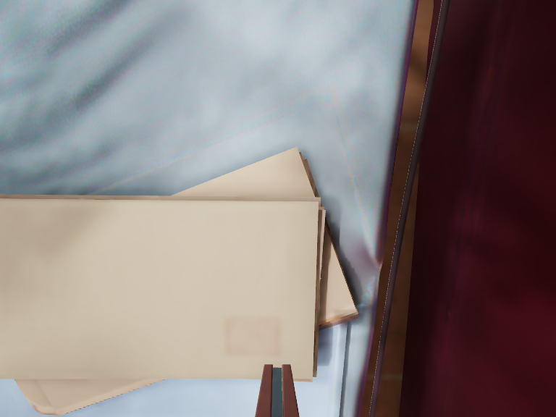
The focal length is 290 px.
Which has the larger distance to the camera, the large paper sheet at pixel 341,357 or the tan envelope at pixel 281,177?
the large paper sheet
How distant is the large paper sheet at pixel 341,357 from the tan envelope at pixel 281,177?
approximately 14 centimeters
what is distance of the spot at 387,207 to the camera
approximately 20 centimeters
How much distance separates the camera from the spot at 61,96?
approximately 18 centimeters
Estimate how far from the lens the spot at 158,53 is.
approximately 18 centimeters
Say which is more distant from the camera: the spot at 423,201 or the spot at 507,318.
the spot at 423,201
